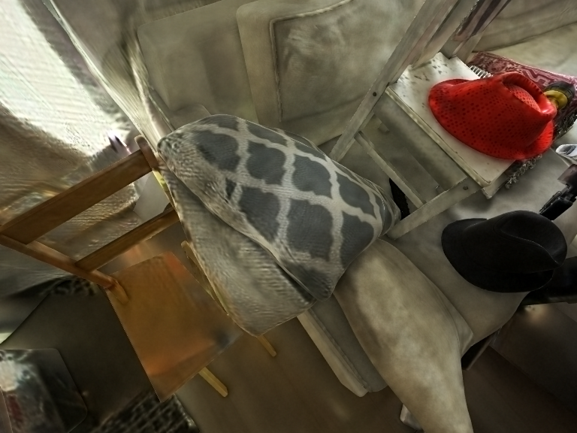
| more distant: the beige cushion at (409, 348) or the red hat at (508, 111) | The red hat. |
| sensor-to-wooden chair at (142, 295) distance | 679mm. |
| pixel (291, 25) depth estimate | 468mm. |
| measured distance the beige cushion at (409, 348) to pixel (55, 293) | 1185mm. |
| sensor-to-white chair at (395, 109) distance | 518mm. |
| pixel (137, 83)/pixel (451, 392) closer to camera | Pixel (451, 392). |
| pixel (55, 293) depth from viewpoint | 961mm. |
